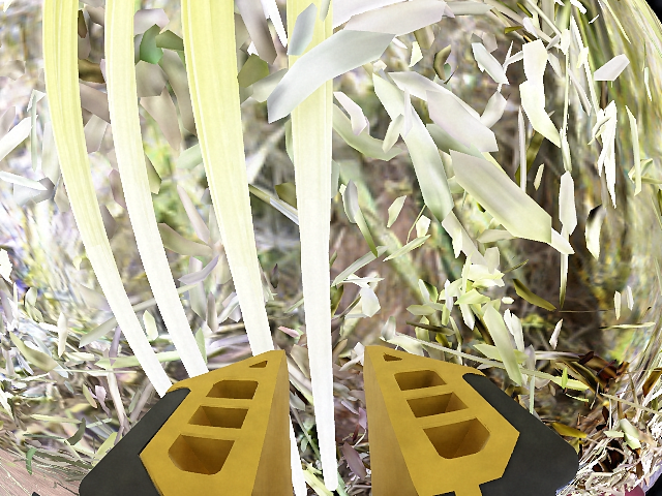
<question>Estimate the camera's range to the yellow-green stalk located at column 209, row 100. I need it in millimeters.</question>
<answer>about 63mm</answer>
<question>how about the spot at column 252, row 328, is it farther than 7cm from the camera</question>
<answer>yes</answer>
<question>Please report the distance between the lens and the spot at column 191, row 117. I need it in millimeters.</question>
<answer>about 107mm</answer>
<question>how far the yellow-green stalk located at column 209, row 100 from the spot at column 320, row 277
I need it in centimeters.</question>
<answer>about 5.6cm</answer>
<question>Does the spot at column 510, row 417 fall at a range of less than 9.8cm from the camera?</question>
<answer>yes</answer>
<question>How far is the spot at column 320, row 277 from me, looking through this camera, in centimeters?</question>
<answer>about 8.4cm</answer>
